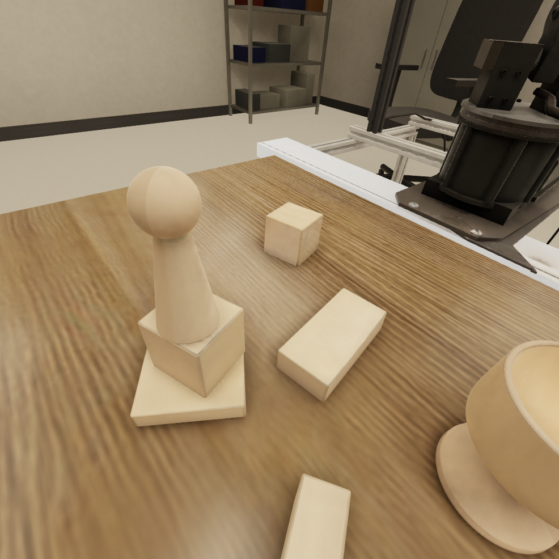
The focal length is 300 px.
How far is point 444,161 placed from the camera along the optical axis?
34.1cm

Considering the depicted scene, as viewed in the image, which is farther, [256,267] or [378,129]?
[378,129]

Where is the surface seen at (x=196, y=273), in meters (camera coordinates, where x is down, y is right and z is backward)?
(-0.002, -0.028, -0.100)

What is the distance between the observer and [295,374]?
0.142 m

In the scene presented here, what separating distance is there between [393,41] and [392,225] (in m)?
0.389

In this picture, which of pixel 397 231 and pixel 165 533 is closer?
pixel 165 533

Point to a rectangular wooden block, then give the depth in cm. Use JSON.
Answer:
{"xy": [308, 517], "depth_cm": 8.2}

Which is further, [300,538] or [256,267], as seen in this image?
[256,267]

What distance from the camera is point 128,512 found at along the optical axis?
104 millimetres

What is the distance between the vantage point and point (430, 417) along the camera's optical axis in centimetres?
13.6

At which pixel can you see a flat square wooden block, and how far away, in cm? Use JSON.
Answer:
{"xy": [156, 409], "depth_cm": 12.2}

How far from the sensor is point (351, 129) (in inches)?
22.90

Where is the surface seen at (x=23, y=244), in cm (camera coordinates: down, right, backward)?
(-2.5, -18.4, -21.6)

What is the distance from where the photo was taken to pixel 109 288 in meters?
0.186

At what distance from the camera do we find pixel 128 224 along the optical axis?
0.802ft

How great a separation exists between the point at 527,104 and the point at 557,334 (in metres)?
0.250

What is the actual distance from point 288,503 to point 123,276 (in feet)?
0.520

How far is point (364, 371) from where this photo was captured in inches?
6.00

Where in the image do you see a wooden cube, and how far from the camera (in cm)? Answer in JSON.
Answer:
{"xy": [183, 361], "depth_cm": 11.6}

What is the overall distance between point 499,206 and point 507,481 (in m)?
0.281
